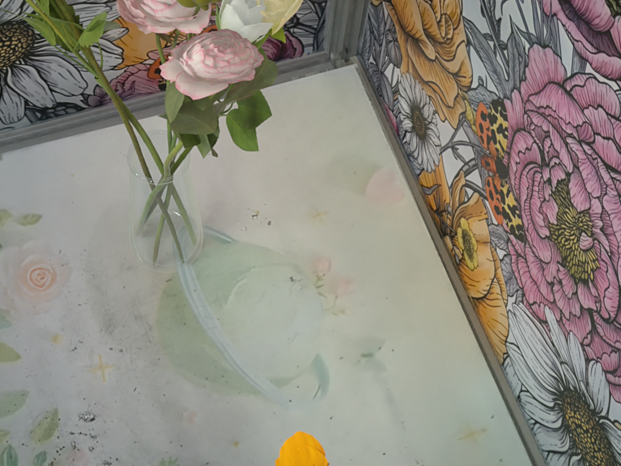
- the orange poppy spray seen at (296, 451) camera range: 1.0 m
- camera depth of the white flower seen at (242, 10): 1.0 m
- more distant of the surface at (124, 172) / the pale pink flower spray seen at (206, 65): the surface at (124, 172)
